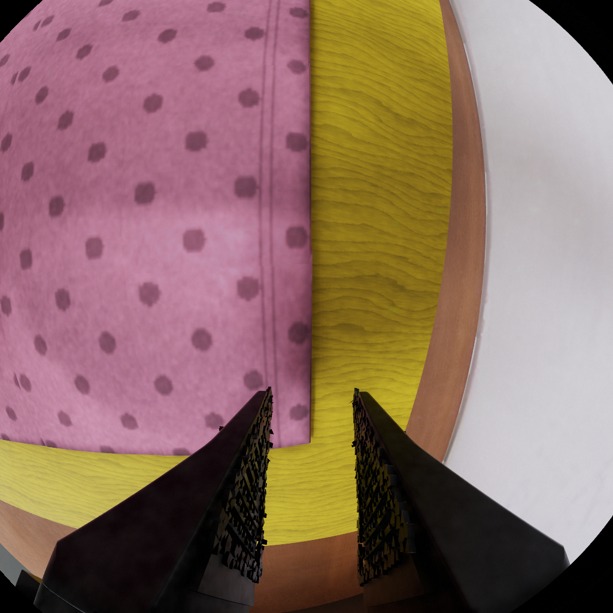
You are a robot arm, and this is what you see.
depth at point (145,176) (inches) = 3.1
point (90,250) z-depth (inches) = 3.0
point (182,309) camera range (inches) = 3.6
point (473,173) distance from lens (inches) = 8.3
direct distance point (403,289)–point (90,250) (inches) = 5.0
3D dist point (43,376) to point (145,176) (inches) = 3.7
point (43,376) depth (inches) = 3.1
